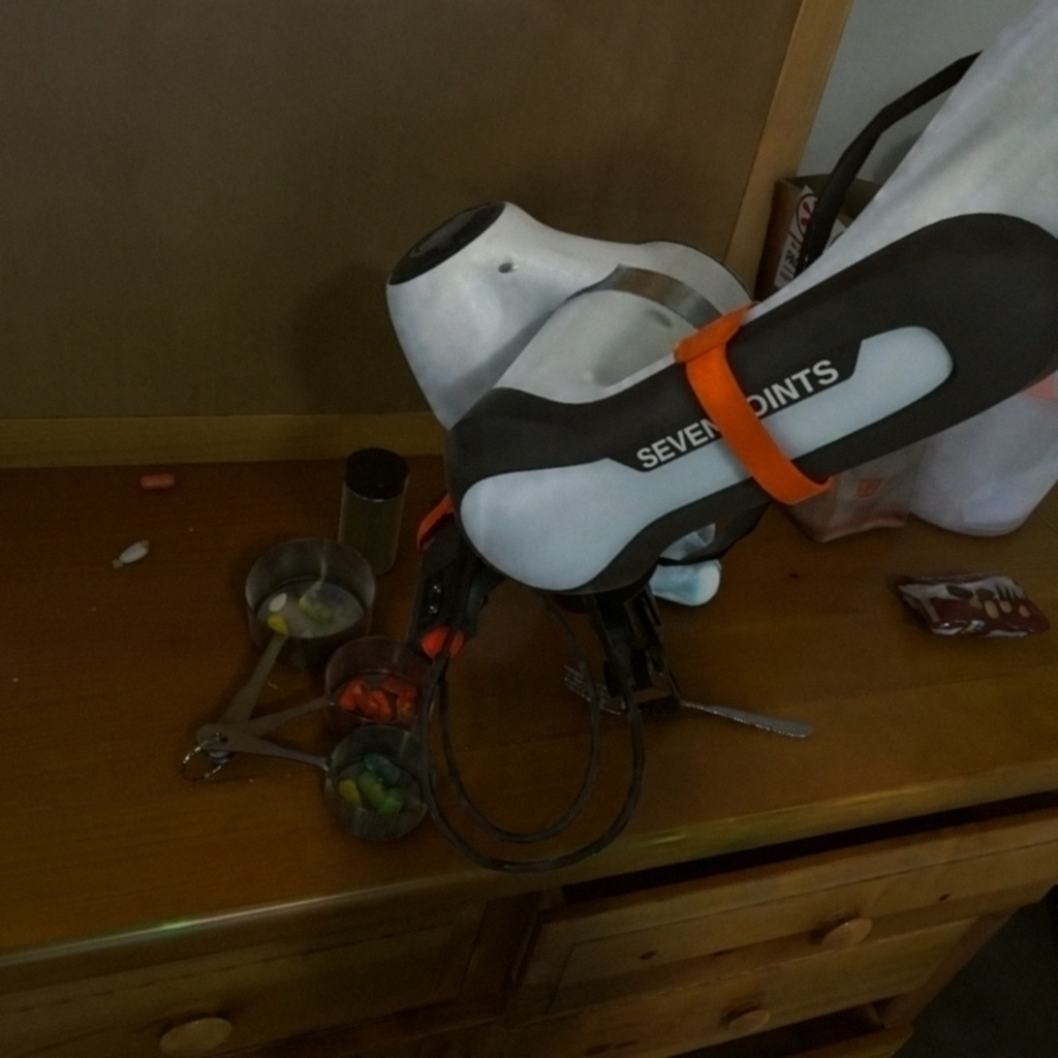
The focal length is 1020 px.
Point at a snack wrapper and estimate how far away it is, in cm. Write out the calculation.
Location: (960, 610)
Edges: (972, 574), (973, 637)
Size in pixels = √((973 - 972)² + (637 - 574)²) = 63 px
True size ≈ 5.4 cm
Depth = focal length × true size / size in pixels = 1020 × 5.4 / 63 = 87.4 cm
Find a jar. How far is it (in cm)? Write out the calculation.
Location: (377, 525)
Edges: (340, 525), (398, 533)
Size in pixels = √((398 - 340)² + (533 - 525)²) = 59 px
True size ≈ 4.2 cm
Depth = focal length × true size / size in pixels = 1020 × 4.2 / 59 = 72.6 cm
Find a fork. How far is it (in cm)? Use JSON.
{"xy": [796, 729], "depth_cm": 70.9}
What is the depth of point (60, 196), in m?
0.657
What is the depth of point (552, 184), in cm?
75.9
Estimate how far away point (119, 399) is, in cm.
75.3
